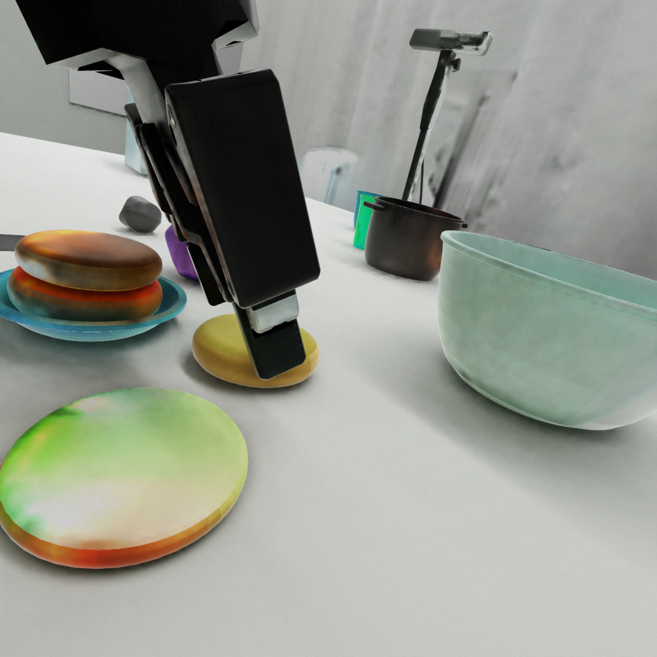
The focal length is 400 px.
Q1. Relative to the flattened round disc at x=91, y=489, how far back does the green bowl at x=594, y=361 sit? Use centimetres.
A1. 7.2 centimeters

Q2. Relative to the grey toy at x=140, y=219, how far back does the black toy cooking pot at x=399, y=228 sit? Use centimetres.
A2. 6.7 centimeters

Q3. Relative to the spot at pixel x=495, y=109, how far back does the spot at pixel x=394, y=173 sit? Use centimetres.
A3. 20.8 centimeters

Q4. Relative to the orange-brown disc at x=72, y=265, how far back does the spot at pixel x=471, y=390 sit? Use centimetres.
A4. 6.2 centimeters

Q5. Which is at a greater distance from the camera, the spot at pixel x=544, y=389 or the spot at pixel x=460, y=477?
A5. the spot at pixel x=544, y=389

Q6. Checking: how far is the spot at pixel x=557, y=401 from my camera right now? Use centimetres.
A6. 19.8 centimeters

